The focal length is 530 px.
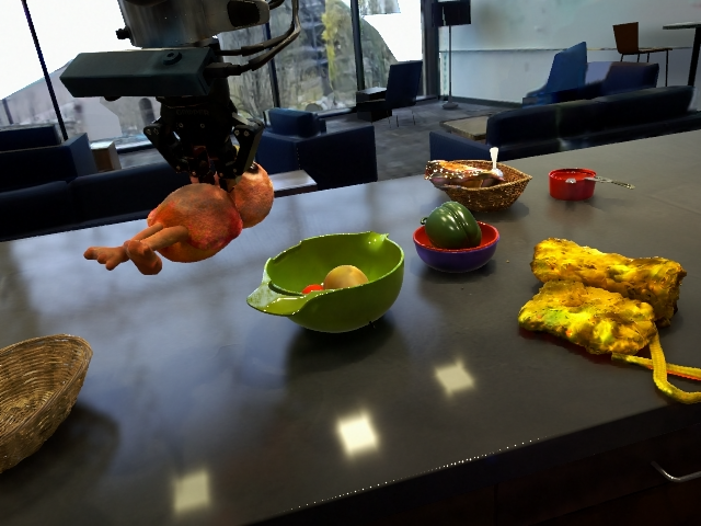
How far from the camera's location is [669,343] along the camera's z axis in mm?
614

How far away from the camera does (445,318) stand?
2.340ft

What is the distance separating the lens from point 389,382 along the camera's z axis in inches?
23.43

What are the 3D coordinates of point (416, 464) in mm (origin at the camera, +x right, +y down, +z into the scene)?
(61, 184, 482)

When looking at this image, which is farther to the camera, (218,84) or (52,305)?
(52,305)

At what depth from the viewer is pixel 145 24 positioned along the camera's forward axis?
458mm

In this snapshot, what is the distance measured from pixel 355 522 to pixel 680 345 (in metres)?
0.423

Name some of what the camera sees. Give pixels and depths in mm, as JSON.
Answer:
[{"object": "pink plush toy", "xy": [184, 218], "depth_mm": 528}, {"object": "wicker basket", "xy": [38, 372], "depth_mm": 638}, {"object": "green bowl", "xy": [332, 306], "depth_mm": 627}, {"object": "purple bowl", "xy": [456, 264], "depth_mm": 808}]

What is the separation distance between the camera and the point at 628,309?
0.624 metres

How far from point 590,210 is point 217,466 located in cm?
85.4

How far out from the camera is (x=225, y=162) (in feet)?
1.917

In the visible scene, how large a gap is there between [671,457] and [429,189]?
800 millimetres

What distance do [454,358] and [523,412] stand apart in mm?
114

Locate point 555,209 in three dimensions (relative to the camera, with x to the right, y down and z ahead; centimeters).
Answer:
(41.3, -10.7, 105.9)

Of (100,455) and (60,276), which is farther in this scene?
(60,276)

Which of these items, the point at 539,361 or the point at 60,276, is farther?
the point at 60,276

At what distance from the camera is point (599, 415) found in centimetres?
51.6

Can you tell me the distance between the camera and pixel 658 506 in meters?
0.634
